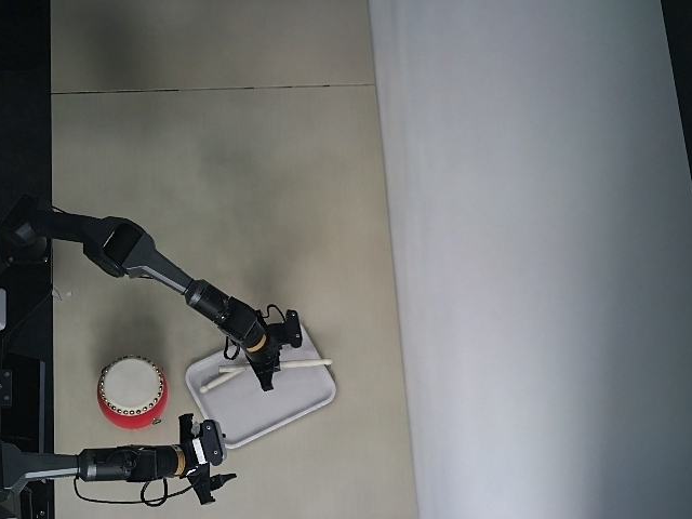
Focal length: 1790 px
- The red drum seen at [146, 393] and pixel [353, 1]: distance? (Unit: feet) Roughly is fine. Tell me briefly.
- Roughly 3 feet in a straight line.
- Pixel [321, 446] from pixel [208, 1], distance? (Unit: feet) Roughly is fine. Tell me briefly.
- That's roughly 3 feet.
- Let me know the depth of the red drum seen at [146, 393]. (Unit: feet) Roughly is fine. Tell me briefly.
- Maybe 11 feet.
